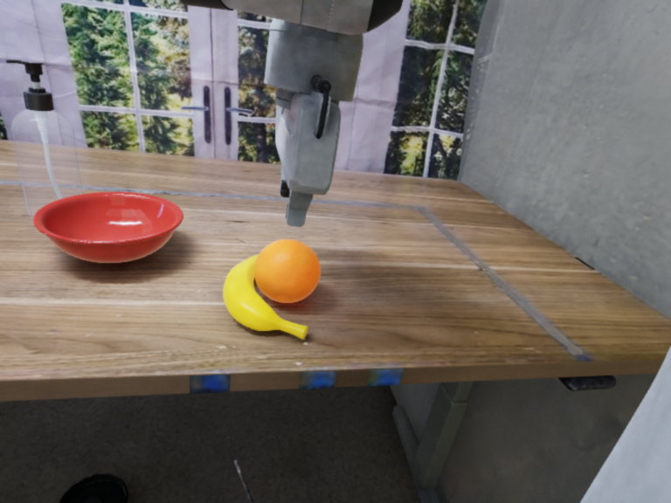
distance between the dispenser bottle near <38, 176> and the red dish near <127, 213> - 114 mm
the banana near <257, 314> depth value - 421 mm
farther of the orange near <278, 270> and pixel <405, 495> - pixel <405, 495>
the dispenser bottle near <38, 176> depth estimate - 543 mm
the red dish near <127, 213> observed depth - 583 mm
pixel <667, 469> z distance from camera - 68 mm
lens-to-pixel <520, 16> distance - 964 mm
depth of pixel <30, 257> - 501 mm
